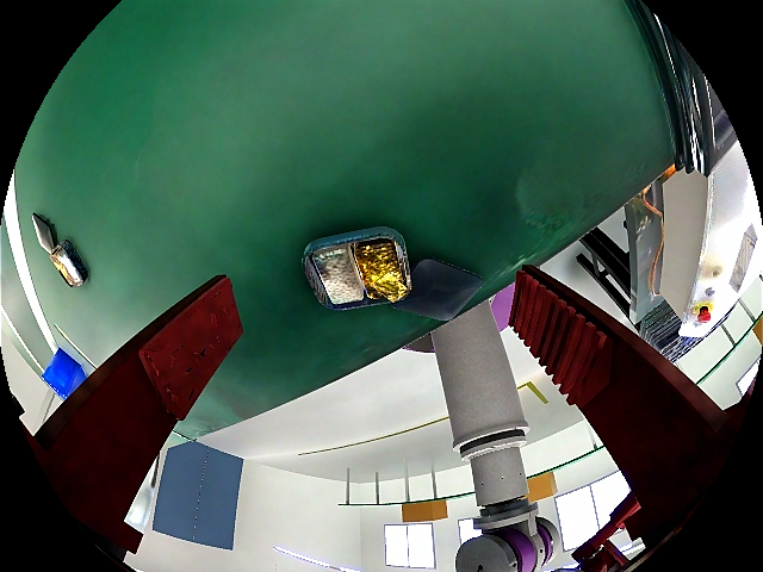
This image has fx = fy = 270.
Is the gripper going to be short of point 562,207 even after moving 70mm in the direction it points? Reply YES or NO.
NO
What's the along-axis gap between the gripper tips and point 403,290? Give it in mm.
About 37mm
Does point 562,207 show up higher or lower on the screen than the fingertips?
Higher
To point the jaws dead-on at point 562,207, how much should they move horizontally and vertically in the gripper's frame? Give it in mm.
Right 90mm; up 31mm
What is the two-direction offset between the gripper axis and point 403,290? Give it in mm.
Right 13mm; down 12mm
